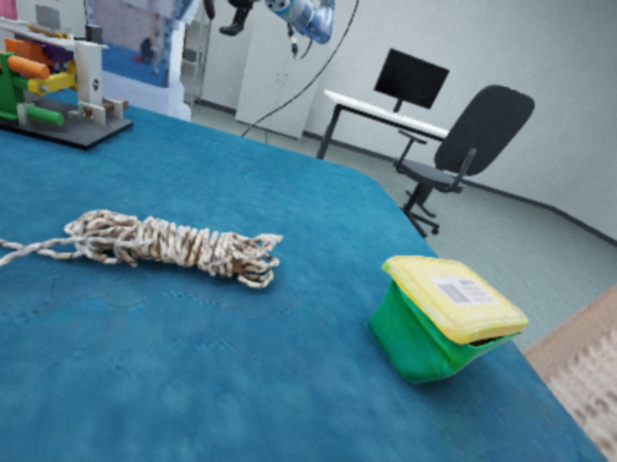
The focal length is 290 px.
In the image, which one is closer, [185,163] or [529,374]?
[529,374]

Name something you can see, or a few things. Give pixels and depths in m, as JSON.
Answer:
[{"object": "post", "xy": [87, 52], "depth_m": 0.396}, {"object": "green box", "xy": [421, 335], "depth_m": 0.224}]

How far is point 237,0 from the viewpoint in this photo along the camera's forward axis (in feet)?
1.329

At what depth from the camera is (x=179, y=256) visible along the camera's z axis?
0.240 metres

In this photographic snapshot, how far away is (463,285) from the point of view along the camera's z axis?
0.244 metres

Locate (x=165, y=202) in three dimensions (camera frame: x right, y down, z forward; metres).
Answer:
(-0.171, -0.034, 0.334)

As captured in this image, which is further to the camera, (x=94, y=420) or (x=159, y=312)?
(x=159, y=312)

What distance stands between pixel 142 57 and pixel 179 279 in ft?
2.411

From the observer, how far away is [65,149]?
0.361 m

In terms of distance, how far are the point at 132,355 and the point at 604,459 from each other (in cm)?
35.4

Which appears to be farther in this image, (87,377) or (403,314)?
(403,314)

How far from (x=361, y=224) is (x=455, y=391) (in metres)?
0.267

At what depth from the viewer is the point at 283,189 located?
487mm

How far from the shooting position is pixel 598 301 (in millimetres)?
305

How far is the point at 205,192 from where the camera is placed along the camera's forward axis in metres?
0.389

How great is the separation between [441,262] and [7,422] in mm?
304

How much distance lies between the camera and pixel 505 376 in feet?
0.927

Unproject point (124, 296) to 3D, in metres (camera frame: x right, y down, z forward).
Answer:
(-0.138, 0.049, 0.209)
